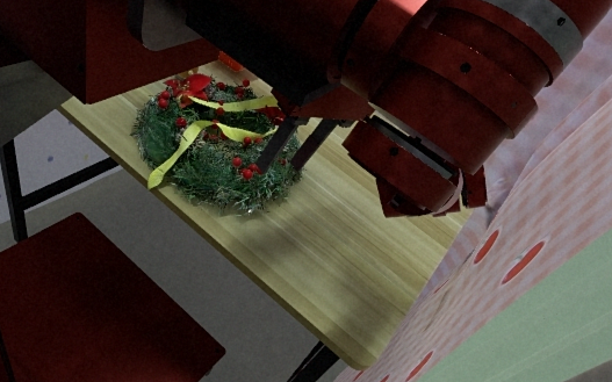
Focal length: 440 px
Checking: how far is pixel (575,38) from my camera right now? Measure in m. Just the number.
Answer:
0.250
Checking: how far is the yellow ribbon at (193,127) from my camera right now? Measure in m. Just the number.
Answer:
0.693
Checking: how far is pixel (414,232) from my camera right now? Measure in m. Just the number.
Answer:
0.844
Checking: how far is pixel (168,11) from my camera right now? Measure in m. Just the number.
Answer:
0.314
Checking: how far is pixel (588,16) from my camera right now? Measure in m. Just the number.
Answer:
0.249
